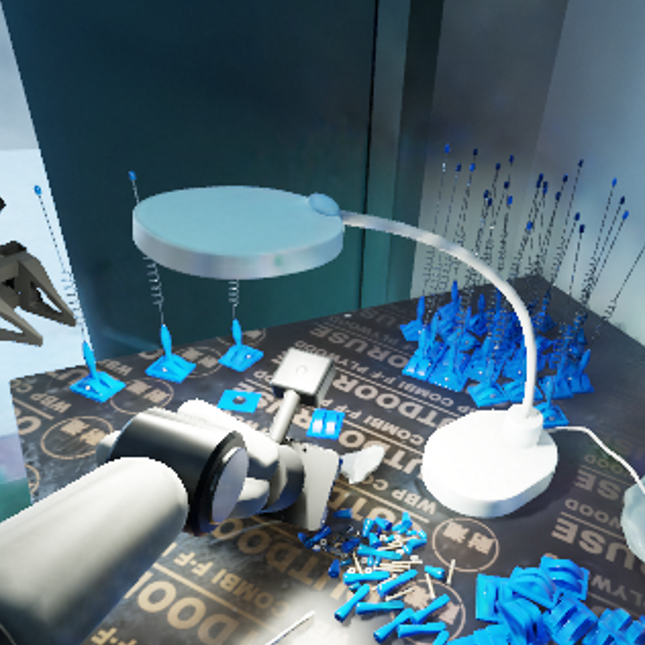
The spot at (182,50) and the white desk lamp seen at (264,239) differ in depth, and the closer of them is the white desk lamp seen at (264,239).
Going straight from the spot at (64,511) to the white desk lamp seen at (264,239) covers 19.0cm.
The spot at (64,511) lies at roughly 27.3cm from the camera.
From where the picture was taken, the spot at (90,203) is about 130.2cm away.
Compared with the spot at (141,231), the spot at (511,292) is farther from the lens by 15.6cm.
